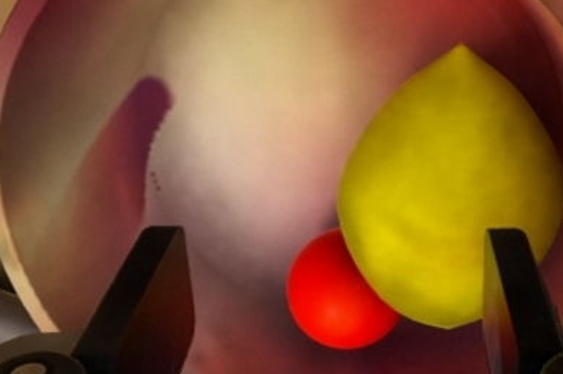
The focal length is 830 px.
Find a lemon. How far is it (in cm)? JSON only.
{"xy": [470, 137], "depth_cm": 14.7}
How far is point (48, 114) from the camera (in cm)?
15.8
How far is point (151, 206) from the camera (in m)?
0.195
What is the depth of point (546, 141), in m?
0.158
